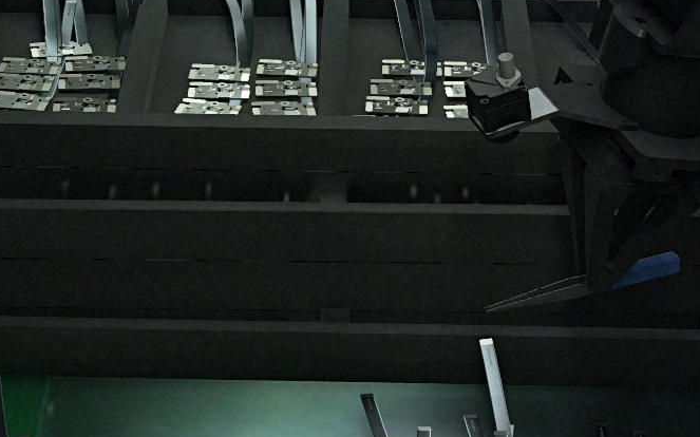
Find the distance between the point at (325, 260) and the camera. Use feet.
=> 4.3 feet.
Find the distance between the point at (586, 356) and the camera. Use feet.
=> 4.3 feet.
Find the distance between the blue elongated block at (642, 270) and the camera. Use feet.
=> 4.0 feet.
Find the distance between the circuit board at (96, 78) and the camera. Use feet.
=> 4.5 feet.
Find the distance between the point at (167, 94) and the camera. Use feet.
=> 4.5 feet.
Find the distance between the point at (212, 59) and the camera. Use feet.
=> 4.6 feet.
